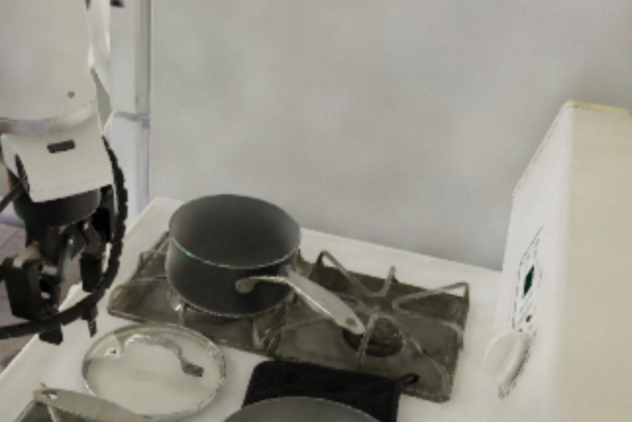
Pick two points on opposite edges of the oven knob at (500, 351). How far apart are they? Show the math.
Physical span ≈ 3.3 cm
Edges: (488, 345), (522, 362)
Apparent span = √((522 − 488)² + (362 − 345)²) = 38 px
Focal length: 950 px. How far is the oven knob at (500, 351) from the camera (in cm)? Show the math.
Depth = focal length × physical span ÷ apparent span = 950 × 3.3 ÷ 38 = 82.5 cm
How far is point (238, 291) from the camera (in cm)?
113.3
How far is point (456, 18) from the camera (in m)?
1.24
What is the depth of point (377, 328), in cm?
119.3
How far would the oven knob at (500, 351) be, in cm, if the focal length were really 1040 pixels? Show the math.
Depth = focal length × physical span ÷ apparent span = 1040 × 3.3 ÷ 38 = 90.3 cm
